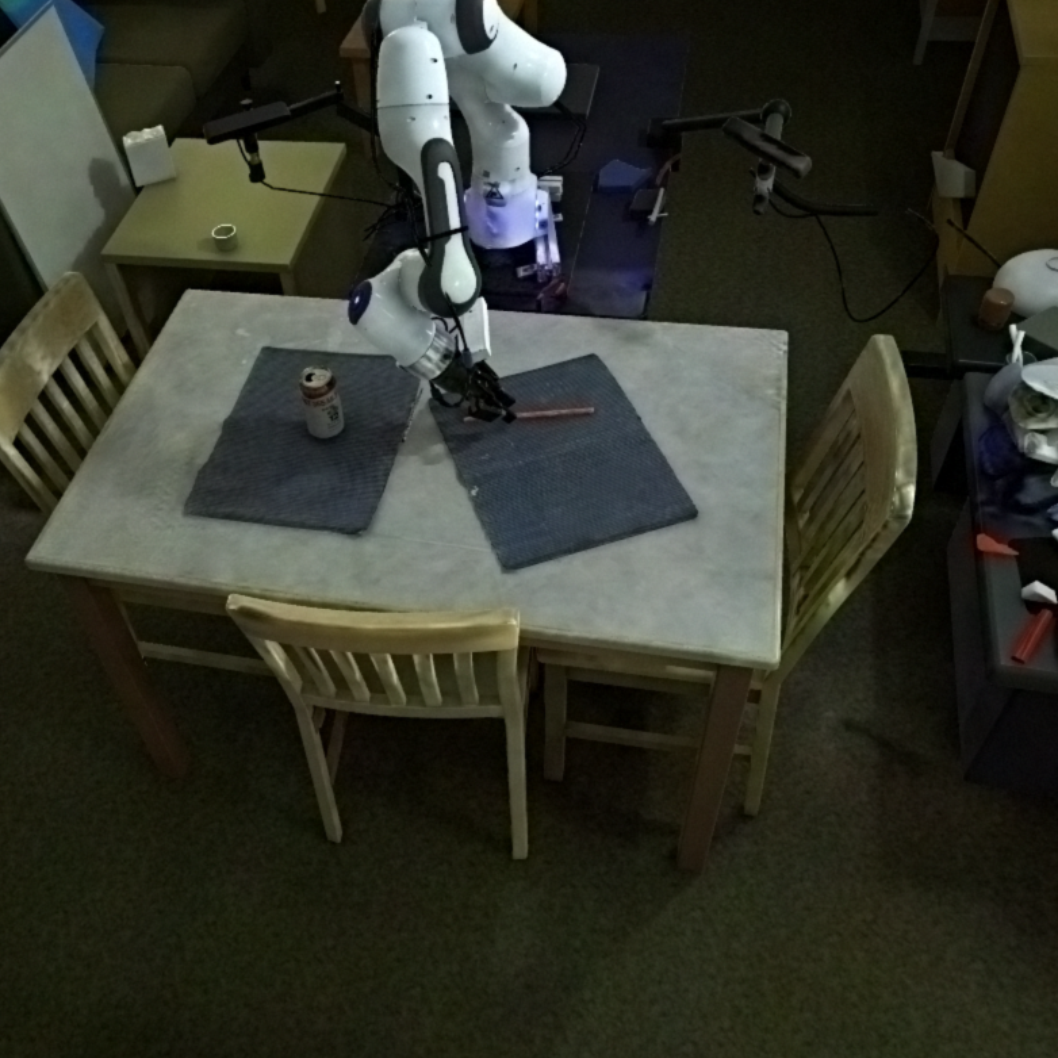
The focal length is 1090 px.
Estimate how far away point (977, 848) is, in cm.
209.5
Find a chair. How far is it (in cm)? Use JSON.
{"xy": [462, 678], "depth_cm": 167.4}
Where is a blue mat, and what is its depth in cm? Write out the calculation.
Position in the image: (568, 472)
Edge pixels: (467, 486), (649, 432)
Apparent size = √((649 − 467)² + (486 − 432)²) = 190 px
Actual size ≈ 32.9 cm
Distance = focal length × actual size ÷ apparent size = 1090 × 32.9 ÷ 190 = 188.7 cm
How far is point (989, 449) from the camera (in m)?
2.142
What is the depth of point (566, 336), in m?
2.052
